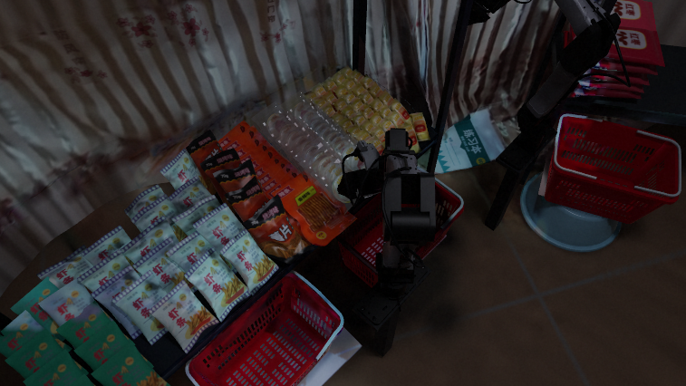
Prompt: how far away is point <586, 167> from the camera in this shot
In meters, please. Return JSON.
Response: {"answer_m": 1.9}

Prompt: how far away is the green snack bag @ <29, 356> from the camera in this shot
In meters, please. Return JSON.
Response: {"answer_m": 1.2}

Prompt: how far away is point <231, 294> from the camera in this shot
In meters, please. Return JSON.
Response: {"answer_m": 1.3}

